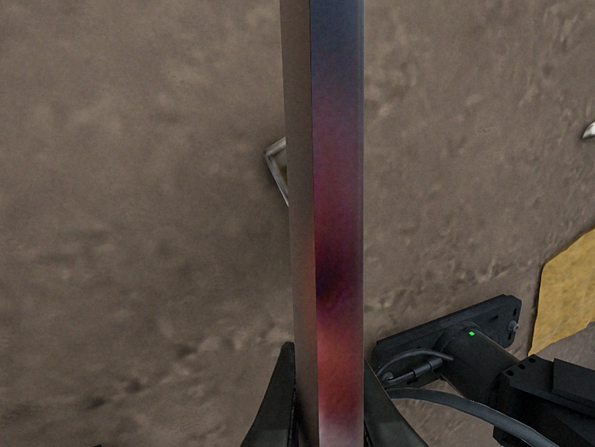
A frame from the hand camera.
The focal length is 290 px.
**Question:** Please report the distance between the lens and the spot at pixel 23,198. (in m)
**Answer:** 0.165

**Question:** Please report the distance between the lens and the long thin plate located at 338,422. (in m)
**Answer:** 0.052

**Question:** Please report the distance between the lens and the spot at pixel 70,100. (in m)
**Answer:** 0.159

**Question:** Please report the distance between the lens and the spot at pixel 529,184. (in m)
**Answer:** 0.304

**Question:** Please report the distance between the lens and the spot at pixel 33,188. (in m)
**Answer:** 0.166

